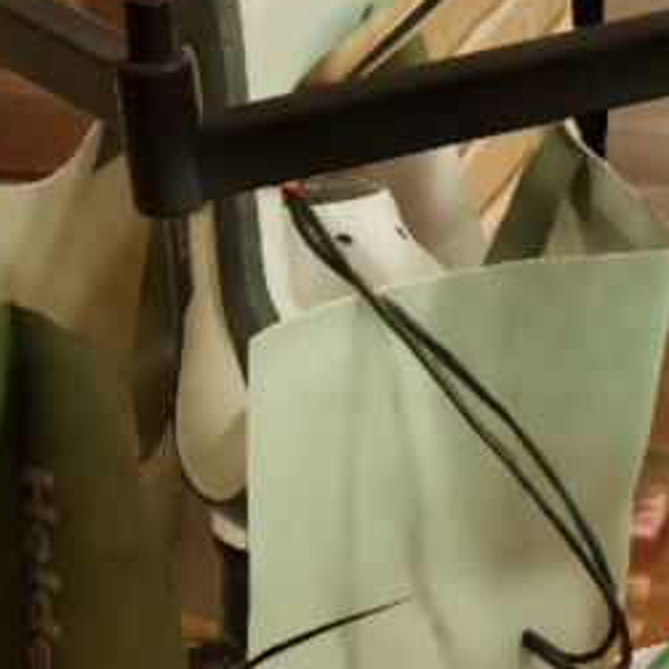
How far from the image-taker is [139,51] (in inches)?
54.52

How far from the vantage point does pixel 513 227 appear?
2149mm

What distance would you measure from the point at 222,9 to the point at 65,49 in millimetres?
535

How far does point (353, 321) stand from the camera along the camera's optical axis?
192.7cm

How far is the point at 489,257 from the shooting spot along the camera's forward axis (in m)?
2.16

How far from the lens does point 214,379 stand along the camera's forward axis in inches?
76.84

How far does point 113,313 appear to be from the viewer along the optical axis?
230.9cm

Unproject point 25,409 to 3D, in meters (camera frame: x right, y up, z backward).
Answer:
(-0.145, -0.035, -2.031)

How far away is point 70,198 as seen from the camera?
2193 mm

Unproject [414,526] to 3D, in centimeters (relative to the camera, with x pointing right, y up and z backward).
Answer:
(3.7, -8.8, -197.8)

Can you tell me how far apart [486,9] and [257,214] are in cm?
77.1

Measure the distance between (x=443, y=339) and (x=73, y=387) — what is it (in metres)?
0.17

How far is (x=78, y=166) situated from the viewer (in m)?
2.18

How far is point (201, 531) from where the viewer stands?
96.84 inches

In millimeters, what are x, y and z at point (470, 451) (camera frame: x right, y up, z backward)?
(63, -54, -1992)
